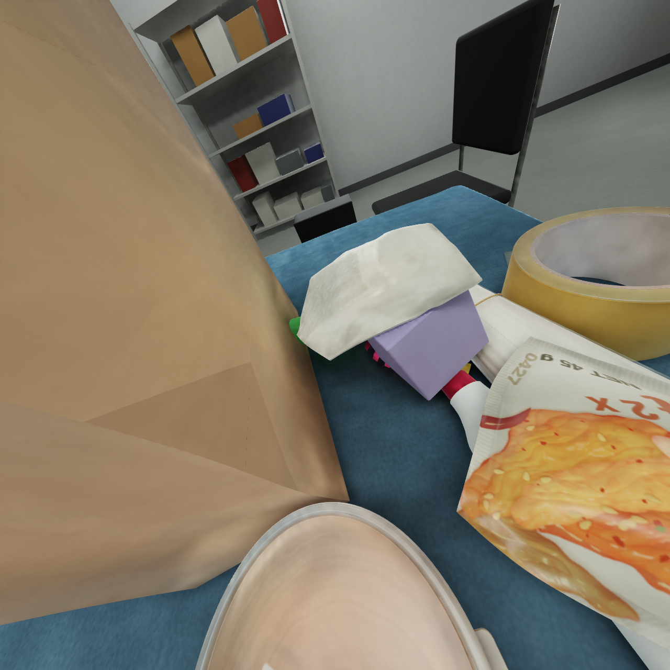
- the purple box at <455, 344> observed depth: 4.6 inches.
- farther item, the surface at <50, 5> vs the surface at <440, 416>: The surface at <440, 416>.
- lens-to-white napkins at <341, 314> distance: 5.4 inches.
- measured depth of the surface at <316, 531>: 3.1 inches.
